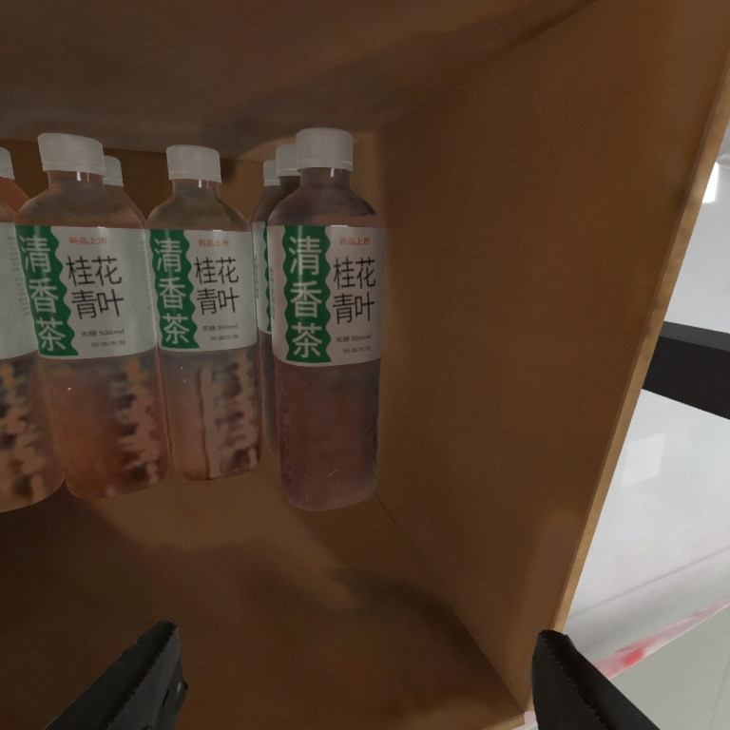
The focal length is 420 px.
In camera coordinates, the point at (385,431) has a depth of 25 cm.
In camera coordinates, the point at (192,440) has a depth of 26 cm.
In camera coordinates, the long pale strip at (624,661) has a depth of 69 cm.
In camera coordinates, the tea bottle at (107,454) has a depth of 25 cm.
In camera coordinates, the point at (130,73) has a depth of 16 cm.
